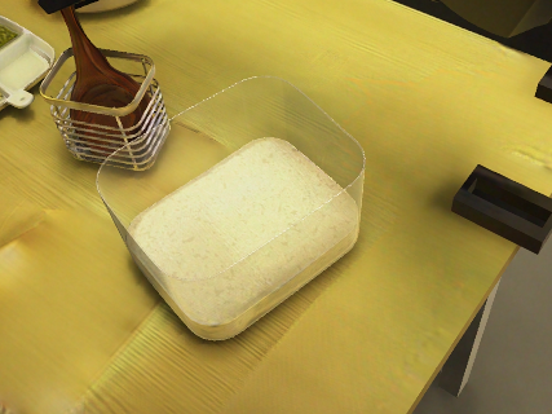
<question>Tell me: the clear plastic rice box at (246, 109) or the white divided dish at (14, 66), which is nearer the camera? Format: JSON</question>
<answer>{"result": "clear plastic rice box"}</answer>
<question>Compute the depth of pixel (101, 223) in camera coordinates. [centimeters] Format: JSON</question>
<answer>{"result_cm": 72.6}</answer>
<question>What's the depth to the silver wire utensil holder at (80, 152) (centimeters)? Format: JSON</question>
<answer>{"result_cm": 77.1}</answer>
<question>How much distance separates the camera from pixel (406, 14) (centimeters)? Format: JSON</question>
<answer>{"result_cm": 87.3}</answer>
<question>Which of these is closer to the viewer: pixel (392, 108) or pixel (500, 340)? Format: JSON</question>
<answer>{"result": "pixel (392, 108)"}</answer>
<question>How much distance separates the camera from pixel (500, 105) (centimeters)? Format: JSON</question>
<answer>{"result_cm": 77.5}</answer>
